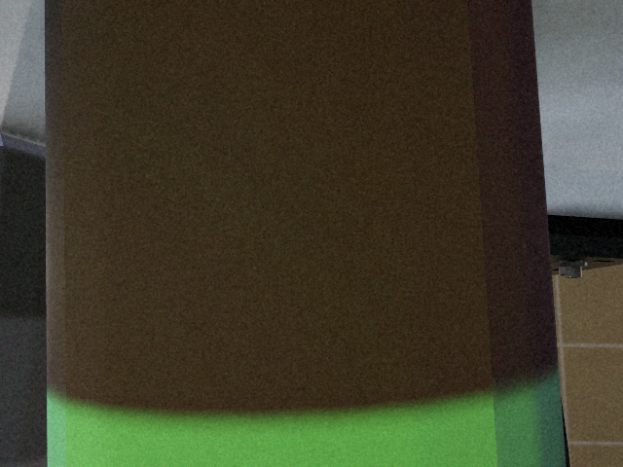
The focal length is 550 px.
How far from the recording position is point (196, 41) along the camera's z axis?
4.9cm

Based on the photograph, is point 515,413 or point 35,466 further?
point 35,466

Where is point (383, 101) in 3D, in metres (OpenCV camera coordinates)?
(0.006, -0.012, 0.048)

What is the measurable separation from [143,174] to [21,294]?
0.451 ft

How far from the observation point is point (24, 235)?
0.548 feet

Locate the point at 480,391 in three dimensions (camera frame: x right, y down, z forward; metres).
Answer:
(0.015, 0.014, 0.050)

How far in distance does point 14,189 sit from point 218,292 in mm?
145

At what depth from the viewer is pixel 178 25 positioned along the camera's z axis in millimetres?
49

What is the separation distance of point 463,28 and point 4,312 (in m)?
0.155

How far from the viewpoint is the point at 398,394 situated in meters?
0.047

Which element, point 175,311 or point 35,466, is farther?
point 35,466

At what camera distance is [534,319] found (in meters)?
0.056

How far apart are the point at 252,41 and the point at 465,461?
0.135 ft

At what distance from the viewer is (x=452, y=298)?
49 millimetres

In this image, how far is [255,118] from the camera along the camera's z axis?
4.7 centimetres

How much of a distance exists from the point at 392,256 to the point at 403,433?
15mm

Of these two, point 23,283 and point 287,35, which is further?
point 23,283

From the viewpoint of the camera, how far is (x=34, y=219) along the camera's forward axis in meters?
0.170

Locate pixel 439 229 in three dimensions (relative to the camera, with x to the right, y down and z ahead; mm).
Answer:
(11, 0, 49)

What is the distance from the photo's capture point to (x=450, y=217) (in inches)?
1.96

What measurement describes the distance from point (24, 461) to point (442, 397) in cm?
15.7
